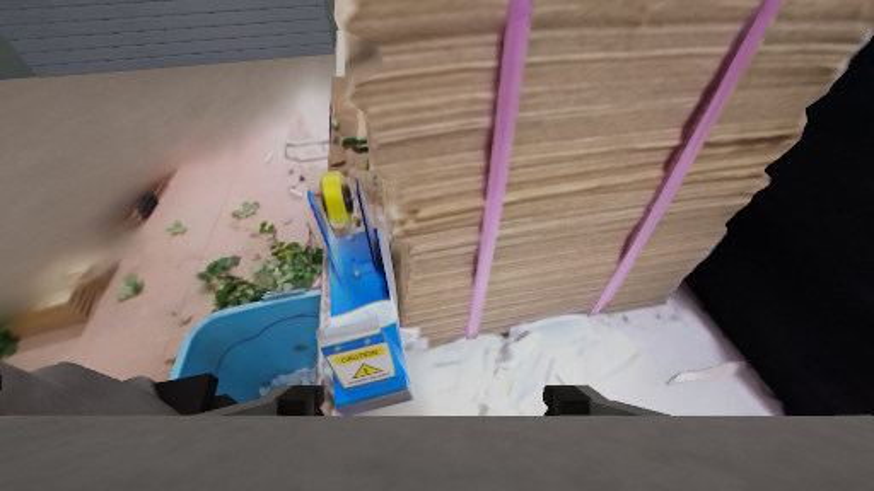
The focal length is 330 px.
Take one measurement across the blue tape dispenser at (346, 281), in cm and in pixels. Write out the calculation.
Actual span ≈ 20.0 cm
Edge pixels: (323, 173), (375, 409)
Span in the image = √((375 - 323)² + (409 - 173)²) = 242 px
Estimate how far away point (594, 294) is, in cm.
31.2
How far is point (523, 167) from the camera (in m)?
0.197
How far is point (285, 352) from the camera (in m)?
0.989
